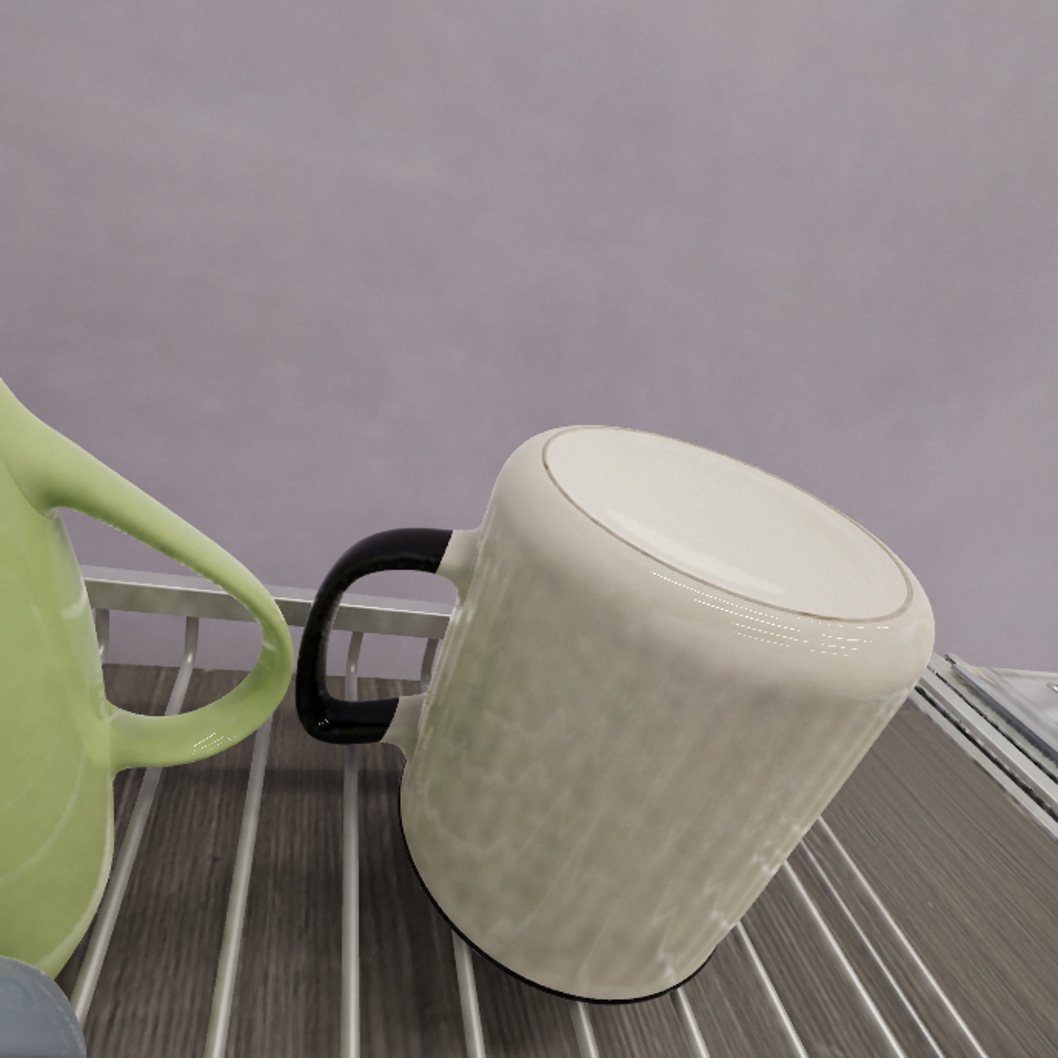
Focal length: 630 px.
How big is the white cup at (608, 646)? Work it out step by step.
Physical size ~ 12.0 cm
Edge pixels: (423, 891), (748, 463)
Size in the image = sqrt((748 - 423)**2 + (891 - 463)**2) = 537 px
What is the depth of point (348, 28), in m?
0.20
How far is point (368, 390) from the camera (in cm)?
25.6
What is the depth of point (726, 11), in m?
0.22
